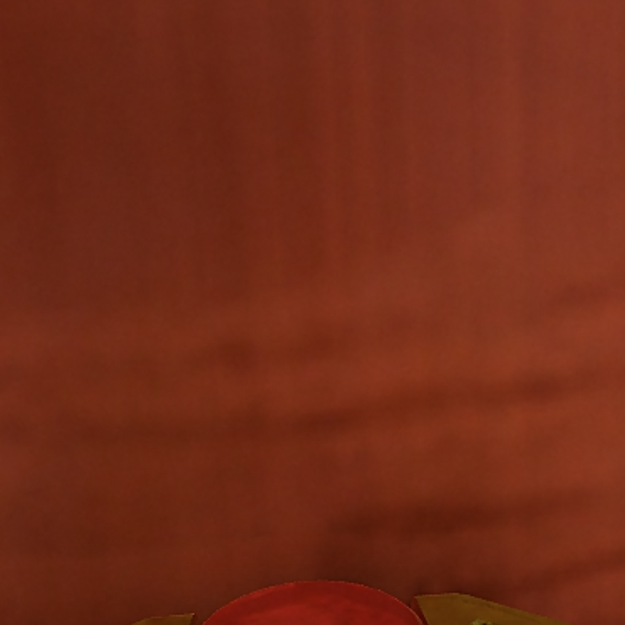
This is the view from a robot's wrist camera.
1. Depth to the surface at <460, 607>, please. In centimetres, please.
8.2
2. Give me the depth of the surface at <364, 615>. In centimetres, please.
8.3
3. How far away does the surface at <247, 614> sit from the point where this was shot (centimetres)?
8.5
4. i need the depth for the surface at <538, 624>
In centimetres, please.
7.8
5. Please tell me the depth of the surface at <320, 617> as seen from the camera. In centimetres, please.
8.4
6. How far does the camera sit from the surface at <289, 593> (centimetres)?
8.9
7. How far are the surface at <538, 624> and the surface at <320, 617> from each other (centimetres)?
2.0
8. Say whether the surface at <460, 614> is located less than 11 cm from the camera that shot this.
yes
